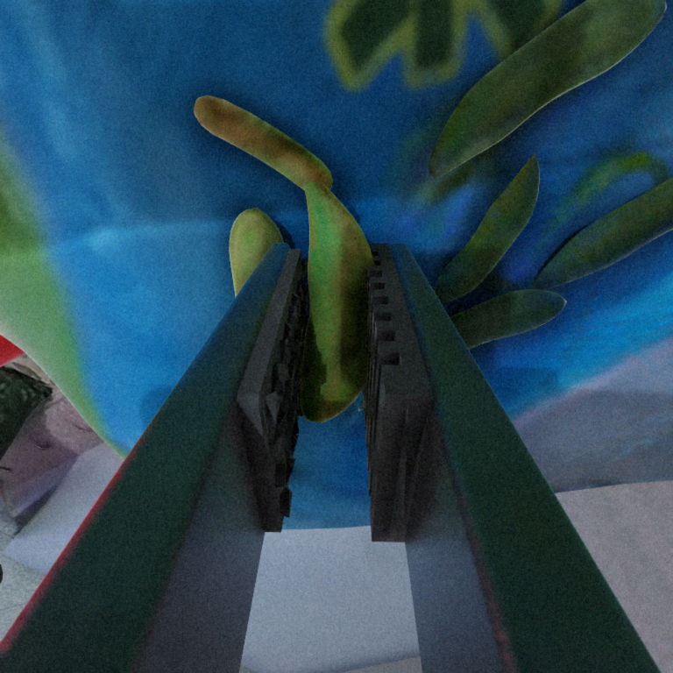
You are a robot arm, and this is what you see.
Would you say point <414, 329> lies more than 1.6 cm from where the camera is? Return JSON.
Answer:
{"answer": true}
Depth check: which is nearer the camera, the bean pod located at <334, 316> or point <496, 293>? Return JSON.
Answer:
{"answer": "bean pod located at <334, 316>"}
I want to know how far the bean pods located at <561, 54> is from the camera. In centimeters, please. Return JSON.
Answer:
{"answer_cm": 6.4}
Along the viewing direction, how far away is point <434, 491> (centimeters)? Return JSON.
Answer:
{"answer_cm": 2.9}
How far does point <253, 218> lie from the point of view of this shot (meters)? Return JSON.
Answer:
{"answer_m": 0.069}
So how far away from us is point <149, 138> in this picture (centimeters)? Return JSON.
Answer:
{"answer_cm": 6.7}
